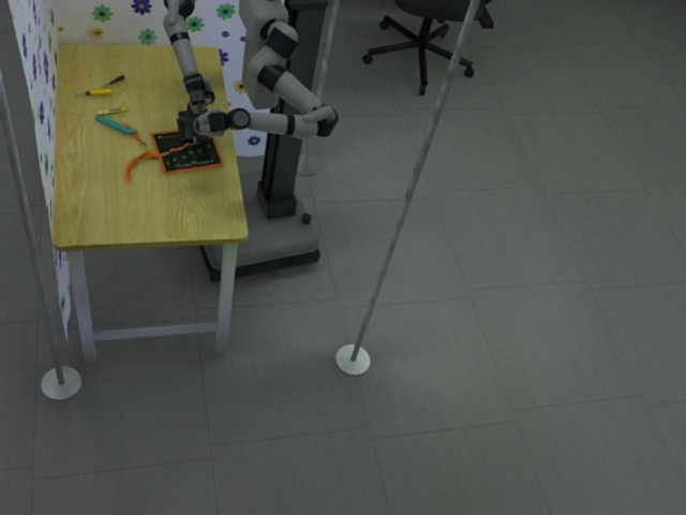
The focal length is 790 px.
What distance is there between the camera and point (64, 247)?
93.21 inches

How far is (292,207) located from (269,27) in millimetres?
957

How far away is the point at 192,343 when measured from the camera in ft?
10.122

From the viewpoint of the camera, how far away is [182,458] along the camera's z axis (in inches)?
109.69

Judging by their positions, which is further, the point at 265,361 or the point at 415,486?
the point at 265,361

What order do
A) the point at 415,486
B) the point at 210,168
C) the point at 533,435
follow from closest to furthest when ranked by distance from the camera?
the point at 210,168 < the point at 415,486 < the point at 533,435

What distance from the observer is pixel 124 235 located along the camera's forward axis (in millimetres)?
2430

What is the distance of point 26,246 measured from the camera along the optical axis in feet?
10.632

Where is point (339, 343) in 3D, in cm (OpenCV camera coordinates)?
(-1.5, 35.2, 320.2)

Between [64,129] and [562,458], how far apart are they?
220.1 cm

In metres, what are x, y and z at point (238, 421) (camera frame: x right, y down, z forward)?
(-0.388, 0.607, 2.913)

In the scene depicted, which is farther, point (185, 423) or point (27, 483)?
point (185, 423)

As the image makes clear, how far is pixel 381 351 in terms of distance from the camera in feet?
10.544

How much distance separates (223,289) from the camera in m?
2.751

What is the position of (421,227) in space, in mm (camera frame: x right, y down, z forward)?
(370, -138, 3686)

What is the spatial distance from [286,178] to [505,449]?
1369 millimetres

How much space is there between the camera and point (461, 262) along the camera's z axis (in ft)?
11.789

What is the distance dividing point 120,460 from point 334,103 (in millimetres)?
2193

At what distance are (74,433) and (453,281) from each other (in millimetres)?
1703

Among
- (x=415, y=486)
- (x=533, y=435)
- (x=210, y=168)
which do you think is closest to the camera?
(x=210, y=168)

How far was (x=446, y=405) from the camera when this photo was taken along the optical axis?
3108mm

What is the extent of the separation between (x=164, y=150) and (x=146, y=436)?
40.07 inches

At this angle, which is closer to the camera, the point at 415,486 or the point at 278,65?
the point at 278,65
